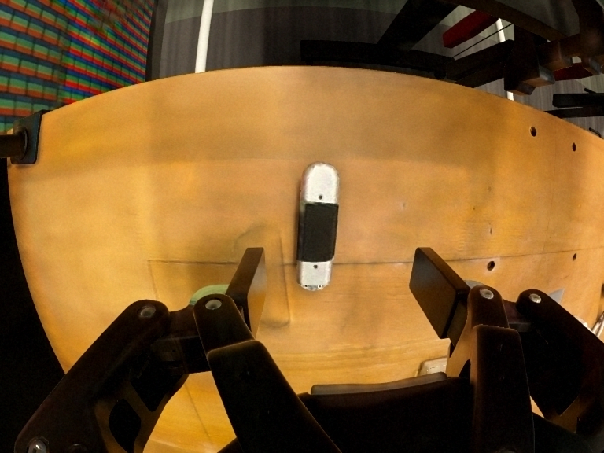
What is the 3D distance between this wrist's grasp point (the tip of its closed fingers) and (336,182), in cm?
5.6

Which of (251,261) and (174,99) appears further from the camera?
(174,99)

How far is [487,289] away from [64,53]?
714 millimetres

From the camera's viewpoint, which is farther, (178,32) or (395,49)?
(178,32)

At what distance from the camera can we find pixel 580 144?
169mm

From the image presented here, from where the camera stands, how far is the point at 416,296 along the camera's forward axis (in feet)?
0.35

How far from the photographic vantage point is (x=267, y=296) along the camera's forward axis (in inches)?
7.92

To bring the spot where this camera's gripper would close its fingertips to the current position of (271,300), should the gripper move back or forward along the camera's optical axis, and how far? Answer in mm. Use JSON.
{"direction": "forward", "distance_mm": 83}

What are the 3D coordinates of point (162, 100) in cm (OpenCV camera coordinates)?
(-10.3, -9.3, 16.4)

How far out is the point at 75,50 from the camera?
0.34m

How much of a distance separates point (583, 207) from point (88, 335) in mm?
590

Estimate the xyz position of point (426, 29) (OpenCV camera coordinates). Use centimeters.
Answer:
(29.8, -47.2, 46.8)

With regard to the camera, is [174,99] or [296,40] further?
[296,40]

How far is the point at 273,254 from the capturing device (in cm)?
19.3

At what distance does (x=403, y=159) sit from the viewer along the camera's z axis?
177 millimetres

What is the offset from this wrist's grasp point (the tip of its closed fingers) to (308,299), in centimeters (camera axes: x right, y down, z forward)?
(-1.2, 4.1, 8.3)

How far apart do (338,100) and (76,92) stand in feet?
1.97

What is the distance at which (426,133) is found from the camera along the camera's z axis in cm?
17.2

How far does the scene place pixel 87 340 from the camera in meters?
0.22

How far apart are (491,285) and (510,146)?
12.7 centimetres

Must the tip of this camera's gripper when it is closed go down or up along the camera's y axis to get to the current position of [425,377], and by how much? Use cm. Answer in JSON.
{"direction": "down", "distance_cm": 1.6}

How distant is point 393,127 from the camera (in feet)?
0.56

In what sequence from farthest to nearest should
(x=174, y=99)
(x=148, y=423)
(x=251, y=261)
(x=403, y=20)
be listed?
(x=403, y=20) → (x=174, y=99) → (x=251, y=261) → (x=148, y=423)

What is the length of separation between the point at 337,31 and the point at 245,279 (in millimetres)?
1022

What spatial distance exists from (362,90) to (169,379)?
19.0 cm

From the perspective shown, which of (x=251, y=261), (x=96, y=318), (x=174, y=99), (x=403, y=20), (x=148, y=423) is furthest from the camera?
(x=403, y=20)

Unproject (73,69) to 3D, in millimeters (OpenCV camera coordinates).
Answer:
(-496, -341, 355)
